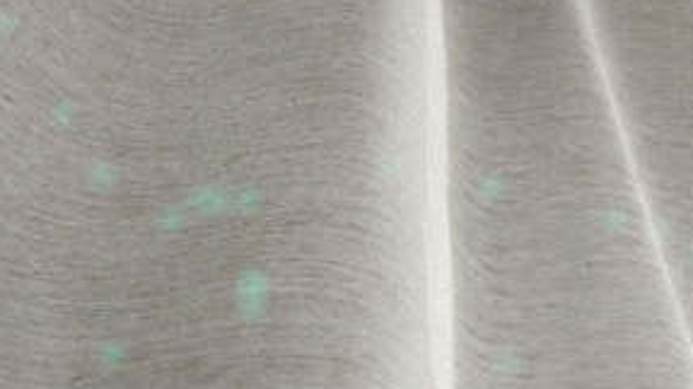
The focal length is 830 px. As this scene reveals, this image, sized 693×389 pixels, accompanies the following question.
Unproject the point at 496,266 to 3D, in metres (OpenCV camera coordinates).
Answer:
(0.111, 0.054, 0.606)

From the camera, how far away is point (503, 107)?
771 mm

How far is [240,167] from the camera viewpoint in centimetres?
38.0

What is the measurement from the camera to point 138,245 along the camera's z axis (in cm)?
35.5

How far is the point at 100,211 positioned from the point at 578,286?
1.149ft

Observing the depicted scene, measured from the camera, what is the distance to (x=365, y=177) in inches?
14.59

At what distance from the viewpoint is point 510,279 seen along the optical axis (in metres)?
0.599

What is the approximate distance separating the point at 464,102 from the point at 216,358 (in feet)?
1.660

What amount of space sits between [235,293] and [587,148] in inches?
18.21

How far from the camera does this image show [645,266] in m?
0.588

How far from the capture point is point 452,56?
0.790 metres

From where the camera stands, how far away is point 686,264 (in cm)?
73.3

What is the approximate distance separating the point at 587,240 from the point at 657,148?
0.304 m

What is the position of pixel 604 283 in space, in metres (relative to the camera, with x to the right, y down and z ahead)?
(0.183, 0.063, 0.575)

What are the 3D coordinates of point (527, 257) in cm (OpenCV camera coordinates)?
(13.7, 4.8, 61.6)

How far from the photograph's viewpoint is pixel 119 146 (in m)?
0.404
